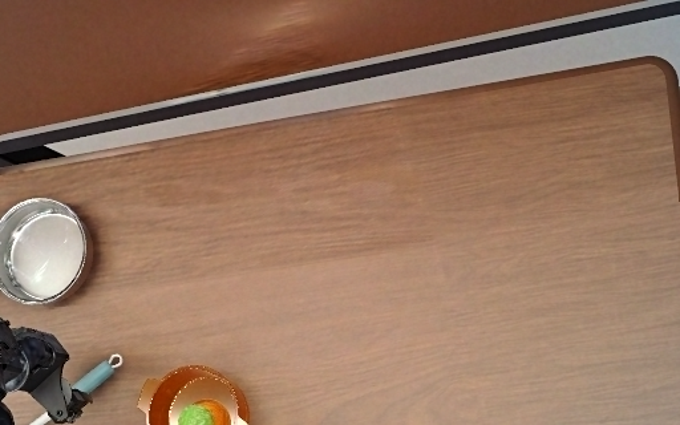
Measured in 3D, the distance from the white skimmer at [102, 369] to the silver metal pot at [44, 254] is 0.4 ft.
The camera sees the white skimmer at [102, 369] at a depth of 5.9 ft.
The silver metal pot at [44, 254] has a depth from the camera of 6.0 ft.
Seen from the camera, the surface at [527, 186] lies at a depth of 5.6 ft.
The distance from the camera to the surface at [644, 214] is 5.5 ft.
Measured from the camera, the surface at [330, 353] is 5.7 ft away.
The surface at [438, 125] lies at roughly 5.7 ft from the camera.
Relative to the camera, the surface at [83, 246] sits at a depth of 6.0 ft.
